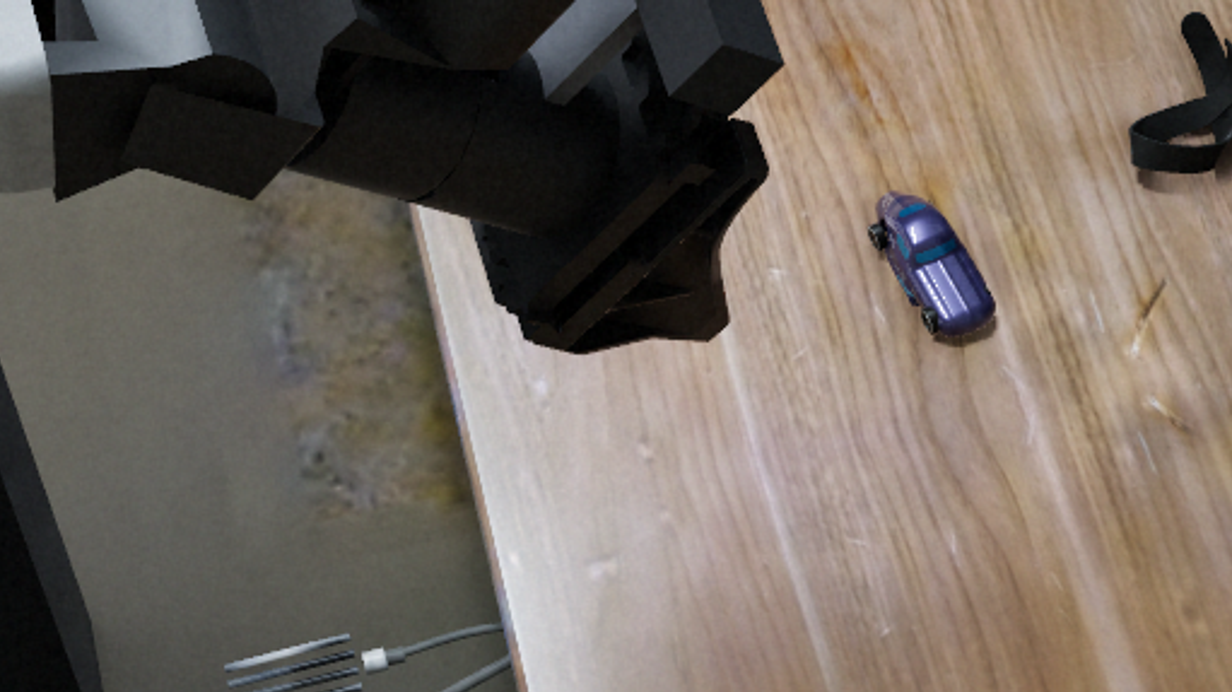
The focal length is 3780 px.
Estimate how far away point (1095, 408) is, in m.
1.469
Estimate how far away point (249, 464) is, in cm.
248.2
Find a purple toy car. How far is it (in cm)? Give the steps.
Location: (914, 223)
Endpoints: (899, 283), (961, 242)
Size in the image = sqrt((961 - 899)**2 + (283 - 242)**2) = 74 px
Physical size ~ 2.9 cm
Distance = focal length * physical size / size in the image = 3780 * 2.9 / 74 = 148.1 cm
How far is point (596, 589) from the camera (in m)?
1.436
